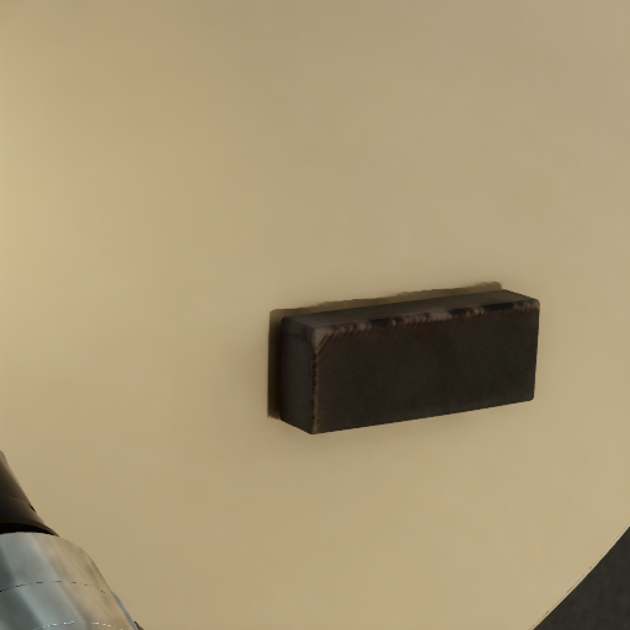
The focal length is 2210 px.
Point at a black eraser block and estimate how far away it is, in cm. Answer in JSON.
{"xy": [320, 351], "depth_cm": 96.6}
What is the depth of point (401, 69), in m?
0.993
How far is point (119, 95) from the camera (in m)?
0.921
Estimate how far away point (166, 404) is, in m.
0.964
